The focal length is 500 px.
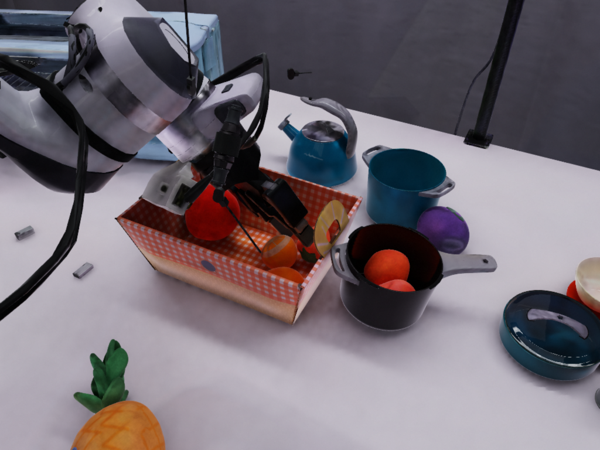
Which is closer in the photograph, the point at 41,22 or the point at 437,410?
the point at 437,410

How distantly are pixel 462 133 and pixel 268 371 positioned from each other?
3.653 feet

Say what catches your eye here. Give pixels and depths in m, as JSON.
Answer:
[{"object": "teal pan", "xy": [562, 372], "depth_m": 0.538}, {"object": "toy orange", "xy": [278, 254], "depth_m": 0.636}, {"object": "black saucepan", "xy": [379, 302], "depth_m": 0.557}, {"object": "teal kettle", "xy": [303, 153], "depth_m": 0.819}, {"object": "orange plush fruit", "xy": [133, 428], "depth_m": 0.431}]

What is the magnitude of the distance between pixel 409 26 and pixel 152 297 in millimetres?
1054

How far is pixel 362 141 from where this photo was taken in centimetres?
94.9

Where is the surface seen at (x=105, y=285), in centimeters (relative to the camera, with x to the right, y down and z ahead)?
(-26.1, 8.1, 66.6)

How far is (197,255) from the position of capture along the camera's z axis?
585mm

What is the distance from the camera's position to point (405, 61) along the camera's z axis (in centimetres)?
140.1

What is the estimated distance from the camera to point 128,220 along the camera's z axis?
2.001 ft

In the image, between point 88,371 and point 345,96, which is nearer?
point 88,371

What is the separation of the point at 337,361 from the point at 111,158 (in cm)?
33.0

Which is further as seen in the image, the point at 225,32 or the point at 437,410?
the point at 225,32

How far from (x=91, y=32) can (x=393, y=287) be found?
15.81 inches

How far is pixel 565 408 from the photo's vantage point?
0.528 metres

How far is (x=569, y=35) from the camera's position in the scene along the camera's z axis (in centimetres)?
117.2

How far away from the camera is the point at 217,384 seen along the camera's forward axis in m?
0.552

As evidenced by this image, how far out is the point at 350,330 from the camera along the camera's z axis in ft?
1.995

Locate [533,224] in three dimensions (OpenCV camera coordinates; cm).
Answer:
(35.7, 0.0, 75.9)
